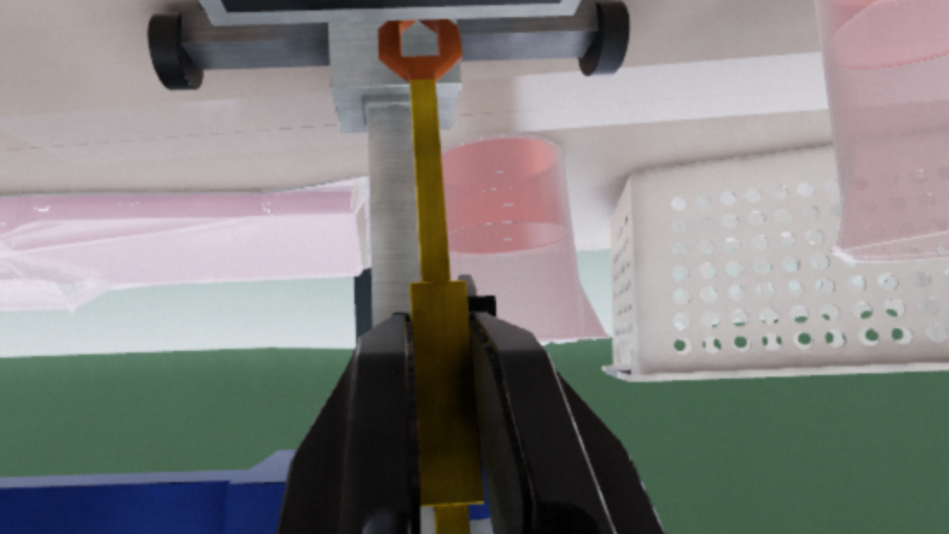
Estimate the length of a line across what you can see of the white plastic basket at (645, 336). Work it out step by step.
True span ≈ 14.4 cm
Edge pixels: (777, 152), (786, 376)
Span in the image = √((786 − 777)² + (376 − 152)²) = 224 px
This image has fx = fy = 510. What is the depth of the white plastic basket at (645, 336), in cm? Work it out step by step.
Depth = focal length × true span / span in the image = 510 × 14.4 / 224 = 32.8 cm
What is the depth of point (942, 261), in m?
0.30
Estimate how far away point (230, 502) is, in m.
0.11
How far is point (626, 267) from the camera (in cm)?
38.3
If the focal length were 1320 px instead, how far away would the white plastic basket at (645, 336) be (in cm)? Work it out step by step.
Depth = focal length × true span / span in the image = 1320 × 14.4 / 224 = 84.9 cm
